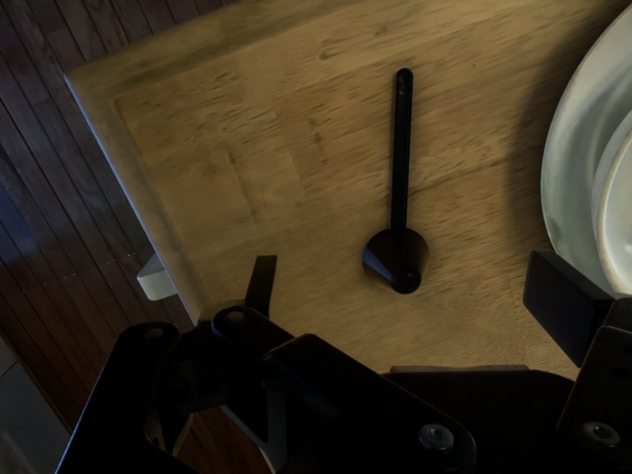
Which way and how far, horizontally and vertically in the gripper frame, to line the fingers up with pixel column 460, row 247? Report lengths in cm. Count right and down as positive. [+5.0, +2.3]
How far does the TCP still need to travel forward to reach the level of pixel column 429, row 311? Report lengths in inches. 2.7
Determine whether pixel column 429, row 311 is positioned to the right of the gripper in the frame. Yes
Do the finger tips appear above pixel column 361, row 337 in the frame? Yes
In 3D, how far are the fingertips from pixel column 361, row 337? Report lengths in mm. 105
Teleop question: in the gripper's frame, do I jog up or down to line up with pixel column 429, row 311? down
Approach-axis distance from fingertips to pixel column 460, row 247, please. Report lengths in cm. 7.0
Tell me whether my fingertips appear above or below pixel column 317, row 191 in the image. Below
